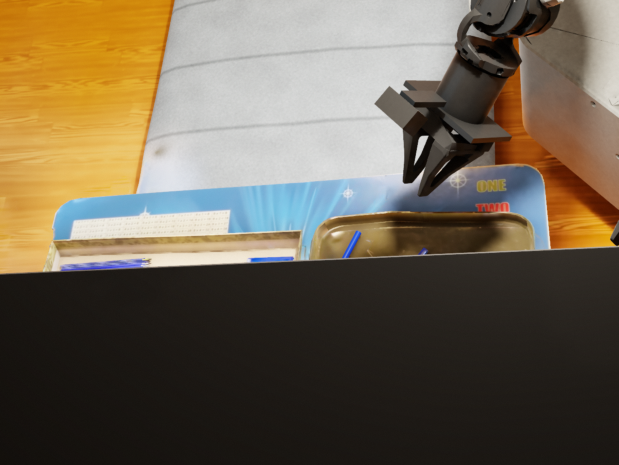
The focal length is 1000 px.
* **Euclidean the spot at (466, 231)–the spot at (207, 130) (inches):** 20.9
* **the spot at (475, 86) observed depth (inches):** 38.0
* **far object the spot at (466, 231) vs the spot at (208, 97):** spot at (208, 97)
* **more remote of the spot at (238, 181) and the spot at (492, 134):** spot at (238, 181)
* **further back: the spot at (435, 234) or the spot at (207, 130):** spot at (207, 130)
